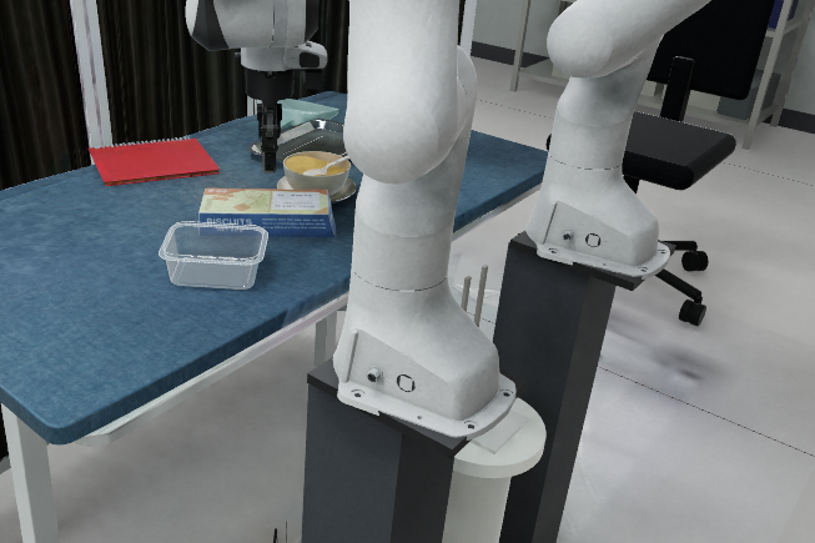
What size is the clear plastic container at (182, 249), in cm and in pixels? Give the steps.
Real span ≈ 14.6 cm
Opposite edges: (158, 252), (263, 258)
Span in the image = √((263 - 158)² + (258 - 252)²) = 105 px
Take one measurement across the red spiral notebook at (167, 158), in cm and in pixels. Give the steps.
Real span ≈ 21.3 cm
Opposite edges: (96, 166), (208, 154)
Span in the image = √((208 - 96)² + (166 - 154)²) = 113 px
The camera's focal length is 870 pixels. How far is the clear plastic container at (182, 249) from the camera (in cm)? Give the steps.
Distance from the camera = focal length · real span / span in the image = 870 · 14.6 / 105 = 121.0 cm
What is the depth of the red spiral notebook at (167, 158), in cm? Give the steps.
Distance from the camera = focal length · real span / span in the image = 870 · 21.3 / 113 = 164.0 cm
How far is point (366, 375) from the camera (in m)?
1.00
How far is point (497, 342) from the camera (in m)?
1.49
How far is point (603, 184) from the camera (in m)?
1.30
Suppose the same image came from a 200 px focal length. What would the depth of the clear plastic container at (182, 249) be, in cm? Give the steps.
Distance from the camera = focal length · real span / span in the image = 200 · 14.6 / 105 = 27.8 cm
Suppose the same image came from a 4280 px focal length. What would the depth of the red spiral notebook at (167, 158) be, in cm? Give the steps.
Distance from the camera = focal length · real span / span in the image = 4280 · 21.3 / 113 = 806.8 cm
